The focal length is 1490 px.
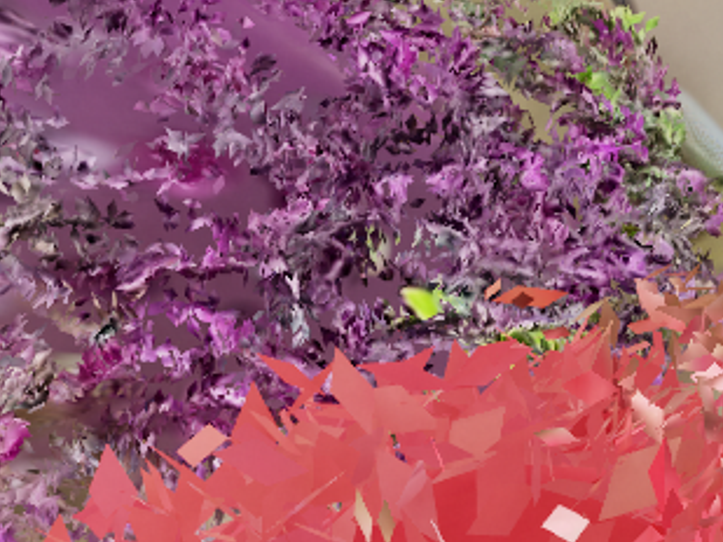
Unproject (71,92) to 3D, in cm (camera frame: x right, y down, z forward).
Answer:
(-6.4, -3.9, 33.5)

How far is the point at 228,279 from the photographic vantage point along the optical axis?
31.6 centimetres

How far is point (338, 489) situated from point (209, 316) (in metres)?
0.19

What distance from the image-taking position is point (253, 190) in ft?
1.03

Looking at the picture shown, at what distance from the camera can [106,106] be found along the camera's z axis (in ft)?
1.08

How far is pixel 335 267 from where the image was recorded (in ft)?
1.03

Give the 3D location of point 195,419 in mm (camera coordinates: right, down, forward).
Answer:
(-35, 32, 315)

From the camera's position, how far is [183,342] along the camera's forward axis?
0.32m

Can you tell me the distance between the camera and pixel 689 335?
0.387 feet

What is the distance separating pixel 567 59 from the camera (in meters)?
0.35

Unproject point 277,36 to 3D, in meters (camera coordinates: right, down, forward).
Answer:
(-0.019, -0.053, 0.348)

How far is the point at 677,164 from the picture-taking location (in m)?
0.37

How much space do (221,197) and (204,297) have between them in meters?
0.02

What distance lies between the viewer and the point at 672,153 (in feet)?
1.27
